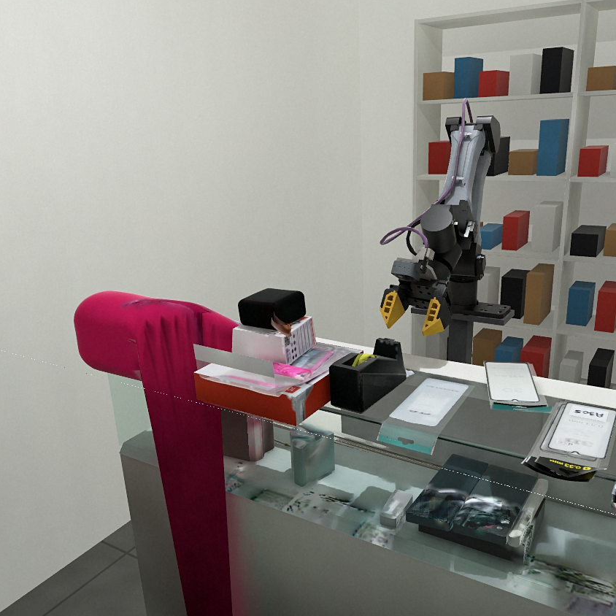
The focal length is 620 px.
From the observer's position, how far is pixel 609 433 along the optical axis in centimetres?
83.5

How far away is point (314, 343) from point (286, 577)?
44.4cm

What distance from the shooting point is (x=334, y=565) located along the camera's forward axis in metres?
1.04

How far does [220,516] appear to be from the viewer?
1113 millimetres

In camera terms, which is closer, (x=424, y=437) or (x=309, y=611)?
(x=424, y=437)

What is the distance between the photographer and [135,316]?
1030 millimetres

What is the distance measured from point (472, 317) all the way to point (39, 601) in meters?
1.78

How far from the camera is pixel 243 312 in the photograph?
100.8 cm

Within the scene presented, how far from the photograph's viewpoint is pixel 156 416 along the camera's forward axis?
41.51 inches

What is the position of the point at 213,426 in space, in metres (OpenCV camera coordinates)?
(-0.164, 0.207, 1.069)

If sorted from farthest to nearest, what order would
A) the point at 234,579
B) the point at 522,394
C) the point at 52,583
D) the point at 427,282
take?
the point at 52,583 → the point at 234,579 → the point at 427,282 → the point at 522,394

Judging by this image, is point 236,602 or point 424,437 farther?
point 236,602

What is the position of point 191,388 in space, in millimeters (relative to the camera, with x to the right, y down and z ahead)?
(-198, 138, 1047)

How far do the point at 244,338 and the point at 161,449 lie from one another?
0.849ft

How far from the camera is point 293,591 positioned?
44.09 inches

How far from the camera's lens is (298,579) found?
3.619 ft

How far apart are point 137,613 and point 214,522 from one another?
3.789 ft
